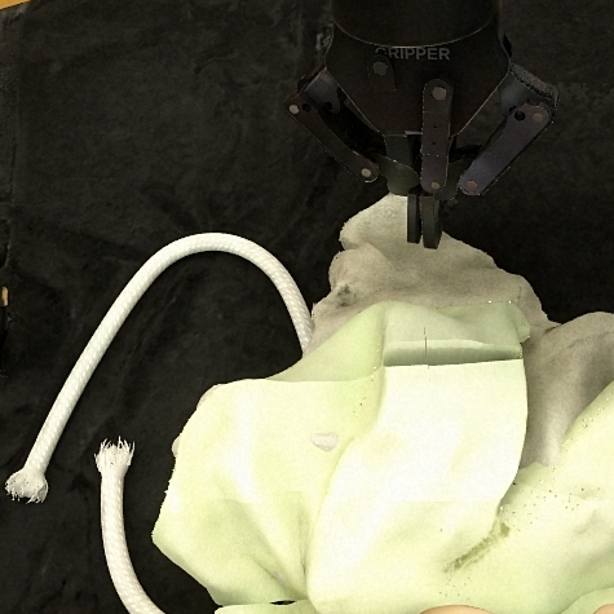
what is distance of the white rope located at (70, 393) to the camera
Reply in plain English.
The camera is 47 centimeters from the white rope located at (70, 393).
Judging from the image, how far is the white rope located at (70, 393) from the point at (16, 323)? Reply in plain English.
About 7 centimeters apart.
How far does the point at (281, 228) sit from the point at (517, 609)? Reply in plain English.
Around 29 centimeters.
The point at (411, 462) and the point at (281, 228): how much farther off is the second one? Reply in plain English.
Just about 18 centimeters.
